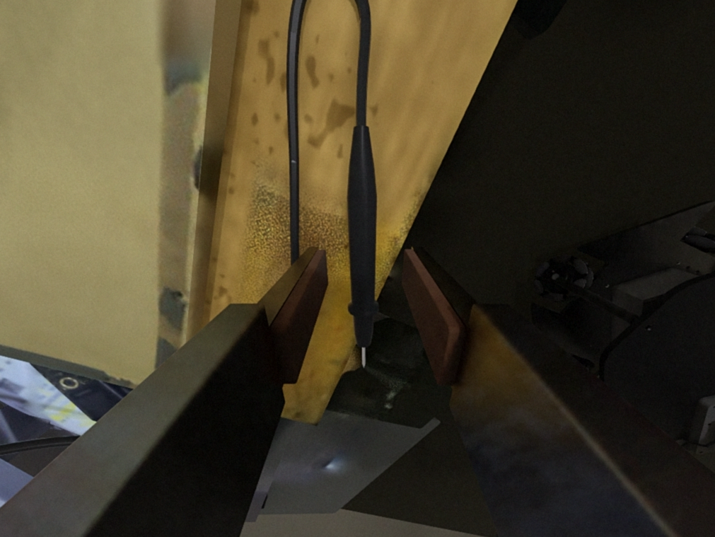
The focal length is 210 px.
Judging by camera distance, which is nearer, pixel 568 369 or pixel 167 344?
pixel 568 369

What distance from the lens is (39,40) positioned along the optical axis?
0.188ft

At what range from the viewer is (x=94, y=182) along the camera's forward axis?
71 millimetres

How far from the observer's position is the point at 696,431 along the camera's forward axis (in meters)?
0.47

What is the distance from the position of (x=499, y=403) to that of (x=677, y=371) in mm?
741

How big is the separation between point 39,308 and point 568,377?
0.17 m

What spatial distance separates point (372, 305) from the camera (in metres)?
0.09

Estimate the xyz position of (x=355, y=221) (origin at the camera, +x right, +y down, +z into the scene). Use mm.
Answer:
(-1, -17, 78)

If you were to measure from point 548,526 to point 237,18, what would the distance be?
11.9 centimetres

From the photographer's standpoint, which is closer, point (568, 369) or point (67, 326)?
point (568, 369)

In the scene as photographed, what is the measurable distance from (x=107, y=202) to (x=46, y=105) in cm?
2.8

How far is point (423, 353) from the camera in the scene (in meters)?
0.26

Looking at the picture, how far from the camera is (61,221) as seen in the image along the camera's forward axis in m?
0.08

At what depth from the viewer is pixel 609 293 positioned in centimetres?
55.8

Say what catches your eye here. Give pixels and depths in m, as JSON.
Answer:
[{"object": "black multimeter probe", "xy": [363, 308], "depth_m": 0.092}]

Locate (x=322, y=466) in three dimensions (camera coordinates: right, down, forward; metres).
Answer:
(-0.070, 0.404, 0.437)

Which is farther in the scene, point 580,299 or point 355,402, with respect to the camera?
point 580,299

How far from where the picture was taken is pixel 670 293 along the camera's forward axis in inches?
13.84
